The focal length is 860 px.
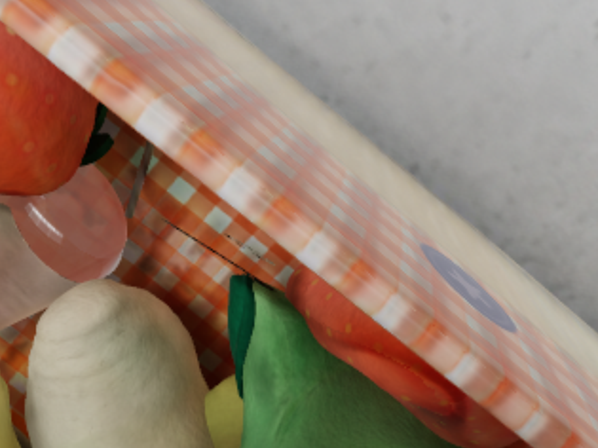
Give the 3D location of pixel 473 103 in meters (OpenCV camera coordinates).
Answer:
(0.038, -0.026, 0.183)

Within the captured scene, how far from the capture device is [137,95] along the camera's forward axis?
87 millimetres

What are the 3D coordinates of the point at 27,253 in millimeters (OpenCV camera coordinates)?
(-54, 6, 179)

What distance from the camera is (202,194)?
0.658 ft

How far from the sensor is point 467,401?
14.2 cm

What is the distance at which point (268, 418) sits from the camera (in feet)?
0.511

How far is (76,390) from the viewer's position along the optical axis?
177 millimetres

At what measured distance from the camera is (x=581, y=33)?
0.172 meters

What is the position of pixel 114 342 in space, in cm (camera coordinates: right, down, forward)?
(-3.7, 2.4, 17.6)

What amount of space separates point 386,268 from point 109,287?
0.319ft

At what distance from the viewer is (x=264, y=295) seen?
16.4cm

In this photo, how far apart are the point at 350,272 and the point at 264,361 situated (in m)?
0.071

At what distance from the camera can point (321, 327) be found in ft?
0.516

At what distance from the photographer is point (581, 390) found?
116mm
